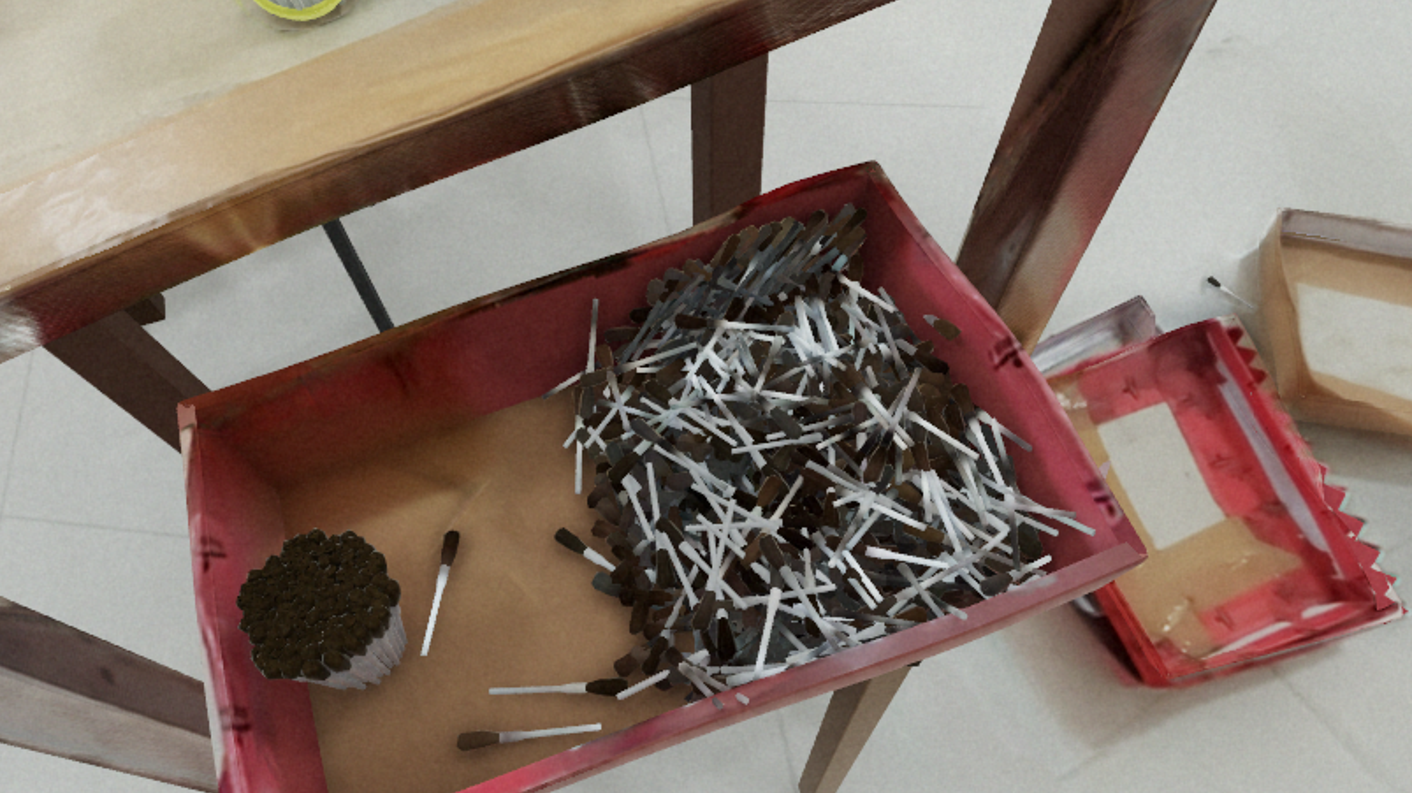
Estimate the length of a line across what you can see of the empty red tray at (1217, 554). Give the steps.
Physical span ≈ 34.3 cm
Edge pixels: (1152, 339), (1278, 651)
Apparent span = √((1278 − 1152)² + (651 − 339)²) = 336 px
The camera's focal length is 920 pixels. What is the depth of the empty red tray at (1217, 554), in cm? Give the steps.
Distance from the camera = focal length × physical span / apparent span = 920 × 34.3 / 336 = 93.9 cm
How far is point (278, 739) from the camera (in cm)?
35.9
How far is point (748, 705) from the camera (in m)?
0.325
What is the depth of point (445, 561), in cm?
40.8
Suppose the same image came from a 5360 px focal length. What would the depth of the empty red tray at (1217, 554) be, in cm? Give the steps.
Distance from the camera = focal length × physical span / apparent span = 5360 × 34.3 / 336 = 547.2 cm
